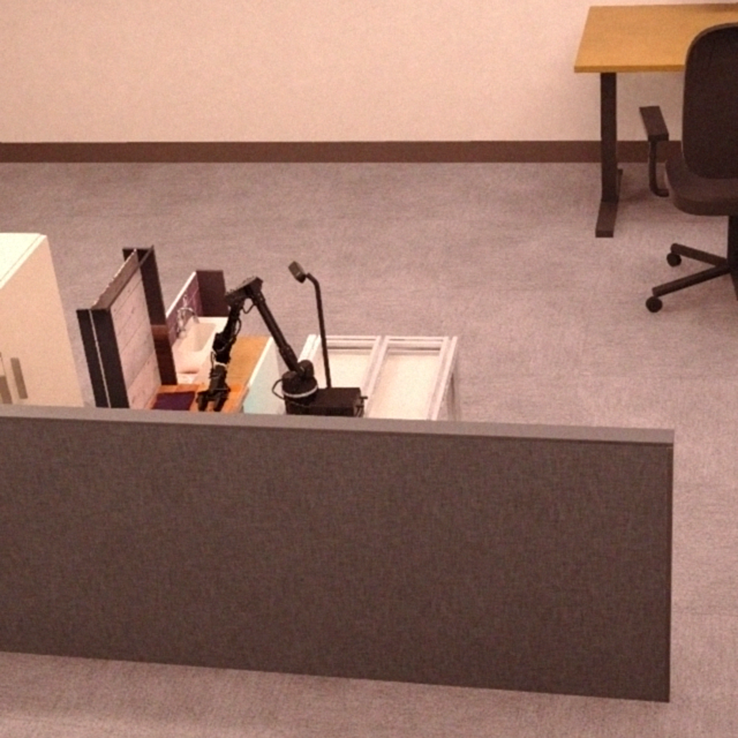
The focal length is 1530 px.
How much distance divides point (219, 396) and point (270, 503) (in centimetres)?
41.0

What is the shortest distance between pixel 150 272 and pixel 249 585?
0.868m

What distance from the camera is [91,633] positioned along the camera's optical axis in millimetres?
4077

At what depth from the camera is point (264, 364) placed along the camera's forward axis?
4.563m

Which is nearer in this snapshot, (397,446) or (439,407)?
(397,446)

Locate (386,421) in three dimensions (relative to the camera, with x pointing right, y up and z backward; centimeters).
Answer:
(4.2, -12.3, -357.1)

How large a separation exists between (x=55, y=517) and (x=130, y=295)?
1.982 ft

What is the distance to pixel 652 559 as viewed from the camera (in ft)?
11.720

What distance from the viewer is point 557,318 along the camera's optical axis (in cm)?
550.6

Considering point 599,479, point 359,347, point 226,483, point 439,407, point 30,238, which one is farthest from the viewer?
point 30,238

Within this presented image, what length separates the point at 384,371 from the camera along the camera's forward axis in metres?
4.274

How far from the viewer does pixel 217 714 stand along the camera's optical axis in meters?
3.895

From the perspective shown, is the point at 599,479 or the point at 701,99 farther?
the point at 701,99

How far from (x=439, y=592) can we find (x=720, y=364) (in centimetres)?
179.8

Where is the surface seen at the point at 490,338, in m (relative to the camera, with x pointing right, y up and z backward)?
(0.432, 0.109, -5.427)

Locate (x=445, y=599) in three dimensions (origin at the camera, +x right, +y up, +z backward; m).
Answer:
(0.189, -0.567, -3.763)

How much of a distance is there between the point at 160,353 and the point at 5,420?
559 millimetres

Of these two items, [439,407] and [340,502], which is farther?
[439,407]

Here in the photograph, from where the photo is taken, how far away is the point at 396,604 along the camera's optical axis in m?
3.805

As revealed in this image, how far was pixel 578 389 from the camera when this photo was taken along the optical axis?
200.13 inches

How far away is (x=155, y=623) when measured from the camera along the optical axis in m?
4.009

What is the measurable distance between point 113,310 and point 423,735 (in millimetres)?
1317

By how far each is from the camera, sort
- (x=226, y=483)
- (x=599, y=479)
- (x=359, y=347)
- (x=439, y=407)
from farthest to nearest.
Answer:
1. (x=359, y=347)
2. (x=439, y=407)
3. (x=226, y=483)
4. (x=599, y=479)
